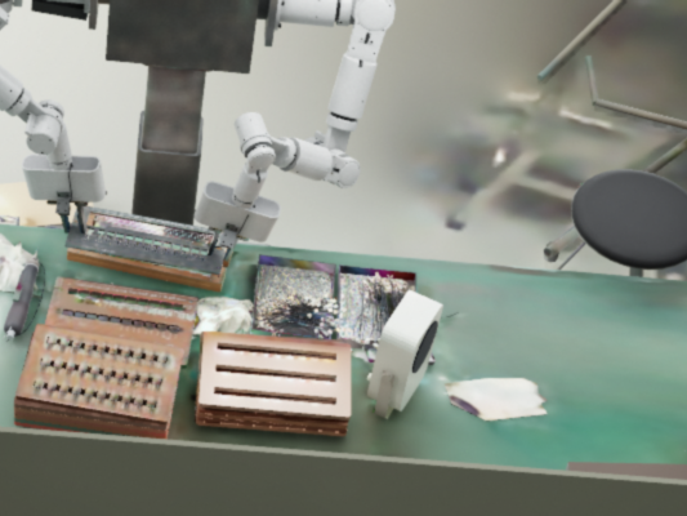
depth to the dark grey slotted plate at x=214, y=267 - 4.43 metres
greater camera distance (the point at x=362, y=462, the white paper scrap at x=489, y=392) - The white paper scrap at x=489, y=392
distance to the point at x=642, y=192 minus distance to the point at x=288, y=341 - 1.04 metres
